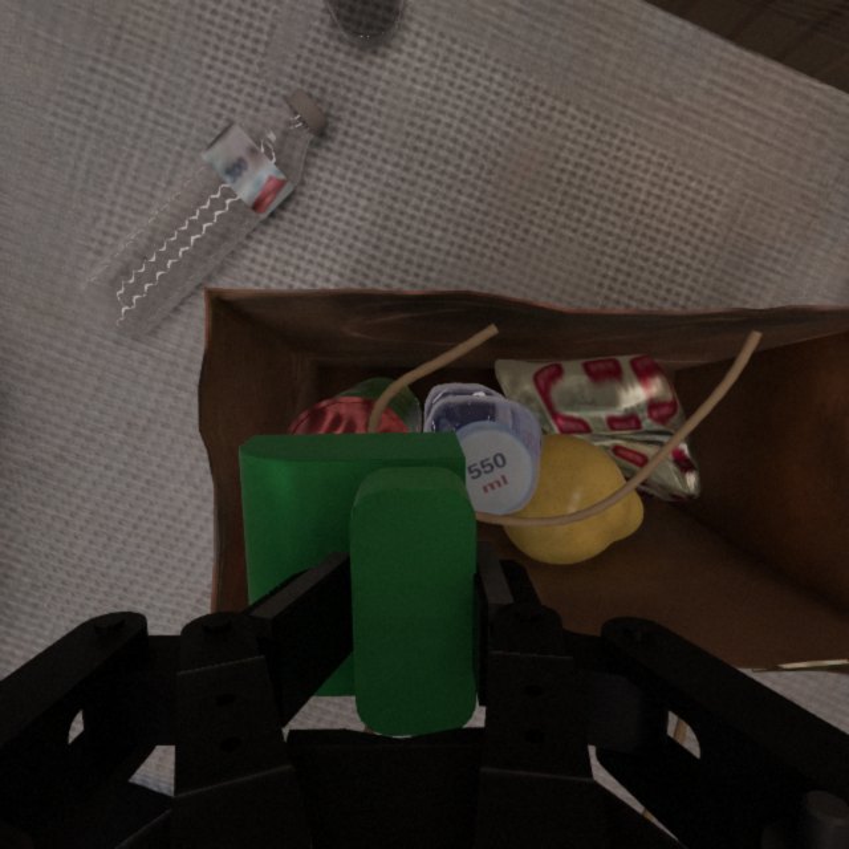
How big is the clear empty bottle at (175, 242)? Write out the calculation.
Real size ≈ 19.1 cm
Endpoints: (102, 316), (300, 117)
Size in pixels = √((300 - 102)² + (316 - 117)²) = 281 px
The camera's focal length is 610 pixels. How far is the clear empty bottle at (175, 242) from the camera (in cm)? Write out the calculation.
Depth = focal length · real size / size in pixels = 610 · 19.1 / 281 = 41.5 cm
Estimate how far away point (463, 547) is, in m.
0.131
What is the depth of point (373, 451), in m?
0.155
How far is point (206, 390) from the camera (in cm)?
20.3
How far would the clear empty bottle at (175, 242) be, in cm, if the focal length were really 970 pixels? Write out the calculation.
Depth = focal length · real size / size in pixels = 970 · 19.1 / 281 = 65.9 cm
